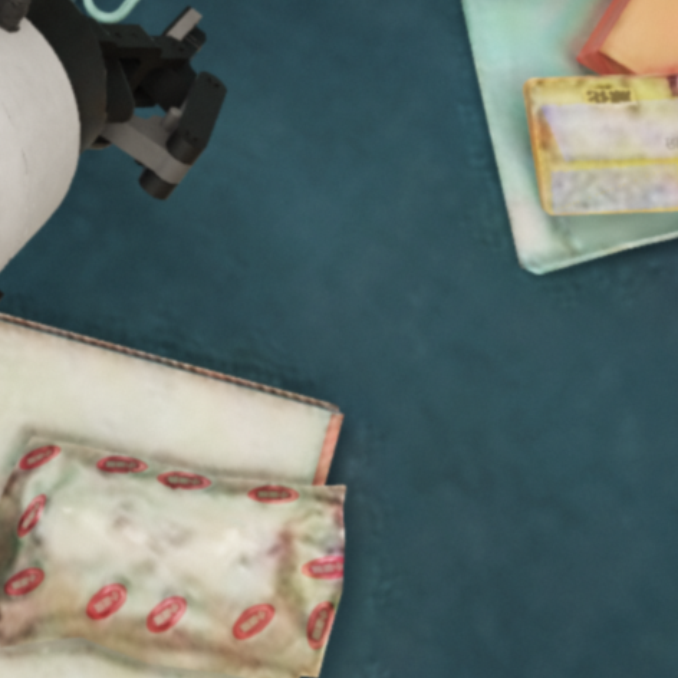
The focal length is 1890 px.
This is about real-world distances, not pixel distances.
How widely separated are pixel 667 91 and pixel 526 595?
245 millimetres

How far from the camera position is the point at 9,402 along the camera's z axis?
0.851 meters

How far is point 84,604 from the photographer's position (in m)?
0.834

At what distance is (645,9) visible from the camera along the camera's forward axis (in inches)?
33.54

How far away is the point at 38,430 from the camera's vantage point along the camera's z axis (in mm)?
853

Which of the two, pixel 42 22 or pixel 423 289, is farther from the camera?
pixel 423 289

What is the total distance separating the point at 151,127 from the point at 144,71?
1.32 inches

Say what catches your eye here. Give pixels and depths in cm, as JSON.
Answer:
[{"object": "orange block", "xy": [671, 42], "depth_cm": 85.4}]

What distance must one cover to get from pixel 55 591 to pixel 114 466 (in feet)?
0.197

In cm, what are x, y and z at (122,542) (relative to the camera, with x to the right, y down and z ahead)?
(-9.4, 8.8, 82.3)

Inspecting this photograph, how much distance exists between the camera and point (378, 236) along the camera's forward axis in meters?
0.890

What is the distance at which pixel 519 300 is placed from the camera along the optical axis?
2.948 ft

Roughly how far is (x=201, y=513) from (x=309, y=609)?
64 mm

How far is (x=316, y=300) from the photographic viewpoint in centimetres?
88.8

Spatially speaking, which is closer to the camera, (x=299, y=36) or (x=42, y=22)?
(x=42, y=22)

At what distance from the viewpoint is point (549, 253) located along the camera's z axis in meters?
0.897

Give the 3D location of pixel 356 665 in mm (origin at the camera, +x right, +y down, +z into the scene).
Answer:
(8, 152, 895)
